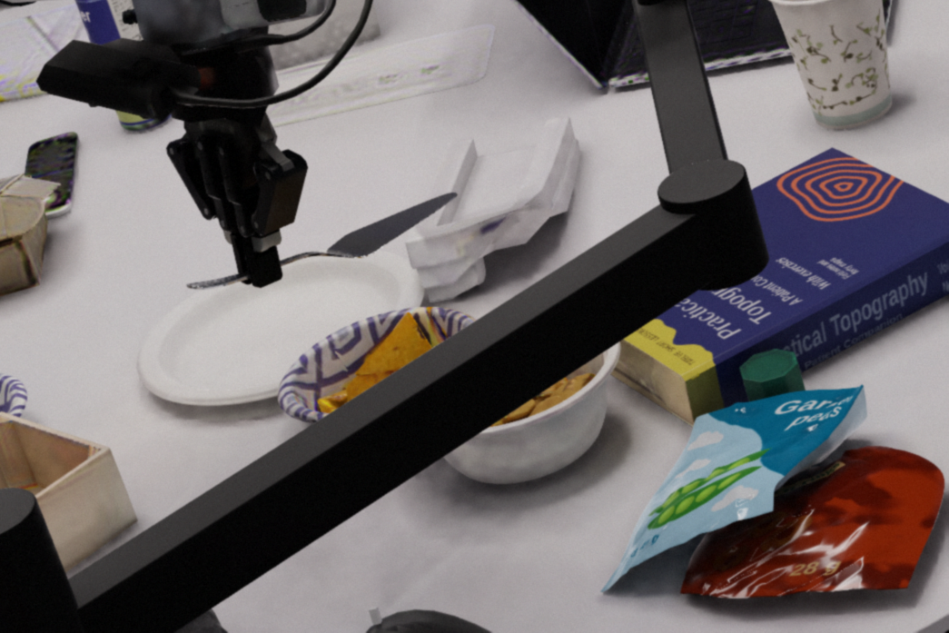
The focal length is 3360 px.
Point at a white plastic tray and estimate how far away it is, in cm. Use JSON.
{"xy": [532, 183], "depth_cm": 250.3}
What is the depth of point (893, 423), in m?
2.151
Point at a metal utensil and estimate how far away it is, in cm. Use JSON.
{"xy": [359, 246], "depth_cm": 230.1}
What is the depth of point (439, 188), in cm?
255.7
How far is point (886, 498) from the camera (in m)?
2.029
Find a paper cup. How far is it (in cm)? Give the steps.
Pixel: (841, 30)
Endpoints: (787, 43), (886, 36)
Span in the image = √((886 − 787)² + (43 − 36)²) = 99 px
Physical span ≈ 7.4 cm
Distance = focal length × physical span / span in the image = 3360 × 7.4 / 99 = 251.2 cm
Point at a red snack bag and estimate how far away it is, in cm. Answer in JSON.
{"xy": [849, 529], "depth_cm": 201.1}
